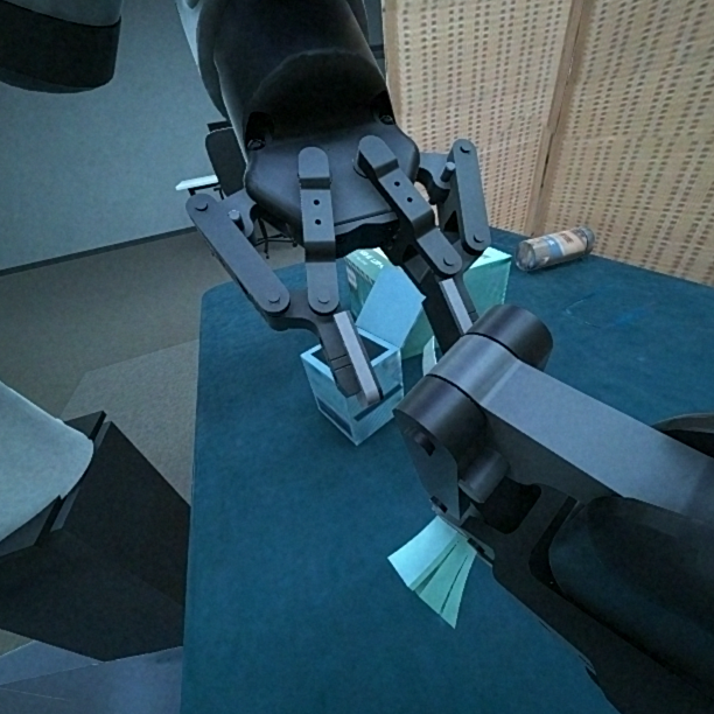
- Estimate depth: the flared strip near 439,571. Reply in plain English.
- About 110 millimetres.
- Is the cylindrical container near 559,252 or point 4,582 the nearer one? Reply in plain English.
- Should be point 4,582.
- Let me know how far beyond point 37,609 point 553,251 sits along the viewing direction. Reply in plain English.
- 184 millimetres farther.
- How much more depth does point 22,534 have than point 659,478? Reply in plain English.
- Just about 243 millimetres.
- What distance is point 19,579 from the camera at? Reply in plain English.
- Roughly 304 millimetres from the viewpoint.
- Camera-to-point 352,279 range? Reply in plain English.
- The camera is 455 millimetres from point 352,279.
